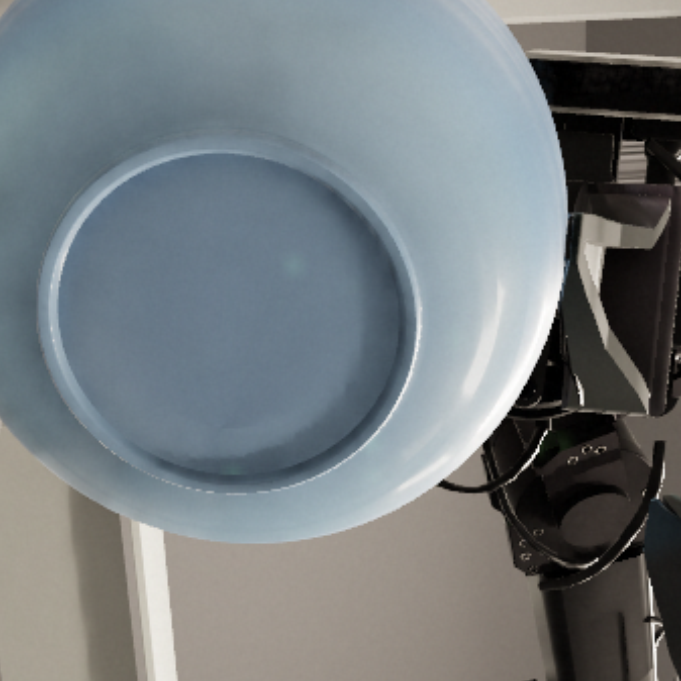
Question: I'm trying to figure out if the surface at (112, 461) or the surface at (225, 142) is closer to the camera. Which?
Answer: surface at (225, 142)

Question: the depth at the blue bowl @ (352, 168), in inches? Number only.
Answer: 6.1

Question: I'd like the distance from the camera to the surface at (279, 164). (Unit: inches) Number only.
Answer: 6.1

